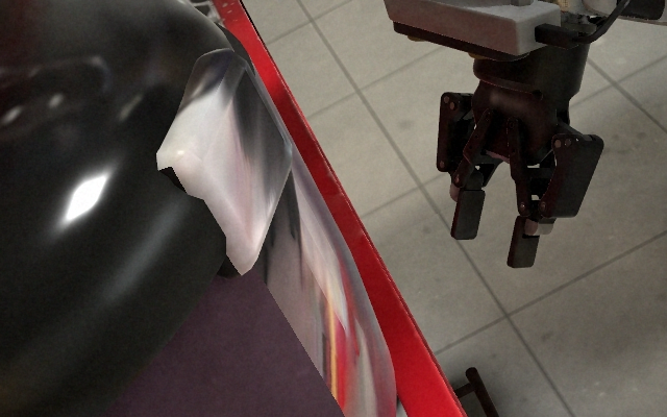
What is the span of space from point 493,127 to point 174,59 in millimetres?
436

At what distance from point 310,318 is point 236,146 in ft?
0.267

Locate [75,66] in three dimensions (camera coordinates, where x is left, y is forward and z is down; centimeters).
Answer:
(8.5, 36.3, -4.7)

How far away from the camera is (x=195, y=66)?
372 millimetres

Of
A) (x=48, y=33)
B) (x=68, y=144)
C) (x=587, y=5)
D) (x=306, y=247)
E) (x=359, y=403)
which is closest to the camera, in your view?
(x=68, y=144)

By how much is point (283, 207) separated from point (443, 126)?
431 mm

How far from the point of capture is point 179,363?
0.353 meters

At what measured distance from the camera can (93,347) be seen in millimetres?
311

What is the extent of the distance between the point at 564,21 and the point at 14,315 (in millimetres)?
508

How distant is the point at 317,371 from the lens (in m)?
0.411

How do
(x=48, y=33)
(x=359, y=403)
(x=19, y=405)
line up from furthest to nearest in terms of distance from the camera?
(x=359, y=403)
(x=48, y=33)
(x=19, y=405)

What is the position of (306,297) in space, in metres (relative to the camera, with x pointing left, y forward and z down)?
(0.010, 0.407, 0.033)

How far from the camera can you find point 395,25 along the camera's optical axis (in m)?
0.747

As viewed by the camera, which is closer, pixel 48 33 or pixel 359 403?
pixel 48 33

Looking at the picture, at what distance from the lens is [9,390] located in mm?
300

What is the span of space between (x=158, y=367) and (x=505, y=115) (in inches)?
18.47

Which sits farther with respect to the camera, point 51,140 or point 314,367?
point 314,367

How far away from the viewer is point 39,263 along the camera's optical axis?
309 millimetres

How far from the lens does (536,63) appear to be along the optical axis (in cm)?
72.5

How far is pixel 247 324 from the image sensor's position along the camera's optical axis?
1.229 ft

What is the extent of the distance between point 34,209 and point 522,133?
486 millimetres

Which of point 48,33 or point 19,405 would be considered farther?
point 48,33

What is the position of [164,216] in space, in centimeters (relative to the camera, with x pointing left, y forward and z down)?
(5.1, 33.0, 0.2)
